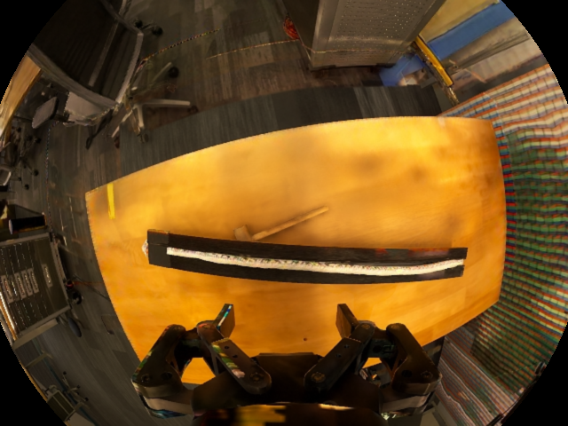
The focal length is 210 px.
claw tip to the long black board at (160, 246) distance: 291 mm
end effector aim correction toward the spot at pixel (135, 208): Left by 339 mm; up by 89 mm
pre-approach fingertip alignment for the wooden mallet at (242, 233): Left by 75 mm; up by 41 mm
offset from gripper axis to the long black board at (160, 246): Left by 233 mm; up by 17 mm
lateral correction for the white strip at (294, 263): Right
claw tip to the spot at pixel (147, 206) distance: 388 mm
